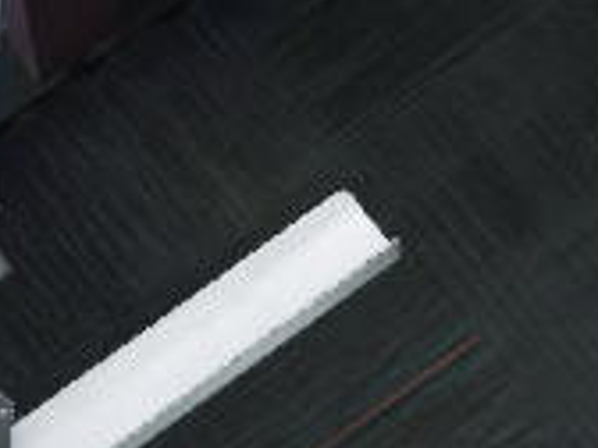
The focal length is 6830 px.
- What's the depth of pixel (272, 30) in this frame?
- approx. 5.7 m
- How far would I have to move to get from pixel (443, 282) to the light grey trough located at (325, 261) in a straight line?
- approx. 1.1 m
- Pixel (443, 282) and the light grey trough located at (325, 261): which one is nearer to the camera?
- the light grey trough located at (325, 261)
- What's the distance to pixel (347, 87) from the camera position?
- approx. 5.7 m
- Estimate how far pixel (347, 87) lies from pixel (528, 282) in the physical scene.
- approx. 0.2 m
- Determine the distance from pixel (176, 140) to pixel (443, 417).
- approx. 0.3 m
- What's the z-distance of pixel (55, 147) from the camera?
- approx. 5.7 m
